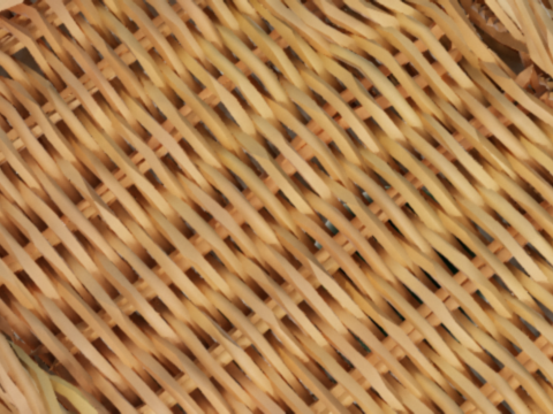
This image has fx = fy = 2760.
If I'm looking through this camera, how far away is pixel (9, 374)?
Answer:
62.7cm
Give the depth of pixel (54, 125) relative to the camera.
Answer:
65.3cm
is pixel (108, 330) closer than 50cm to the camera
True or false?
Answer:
false
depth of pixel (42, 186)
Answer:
65.0cm
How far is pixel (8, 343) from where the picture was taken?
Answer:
63.4cm
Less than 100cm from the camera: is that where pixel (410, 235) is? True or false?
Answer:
true
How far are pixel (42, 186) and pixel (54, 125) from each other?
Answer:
1.5cm
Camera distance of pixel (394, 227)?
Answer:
65.9cm
